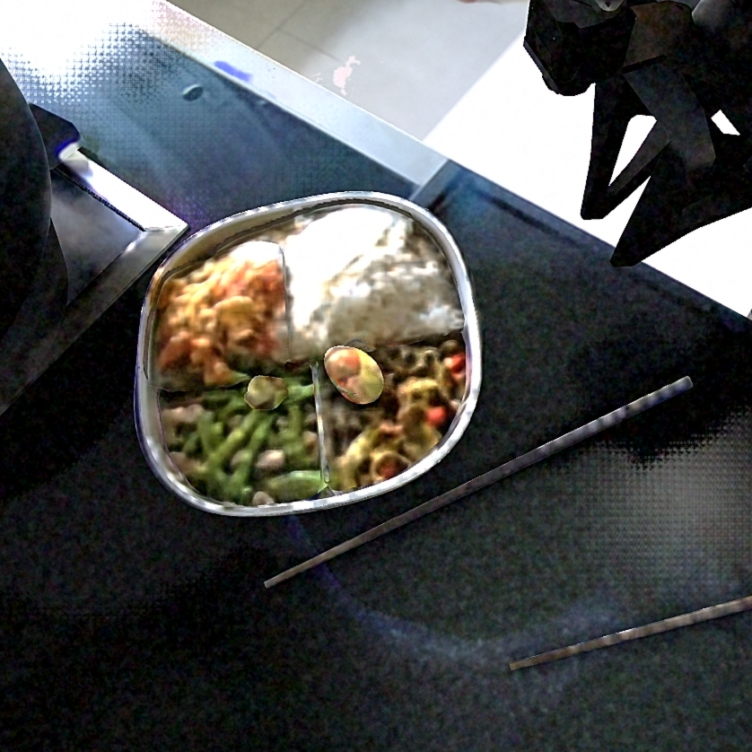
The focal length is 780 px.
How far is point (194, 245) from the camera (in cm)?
42.7
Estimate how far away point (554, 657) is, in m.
0.369
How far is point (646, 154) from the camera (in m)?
0.360
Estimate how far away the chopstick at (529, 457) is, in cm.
40.3
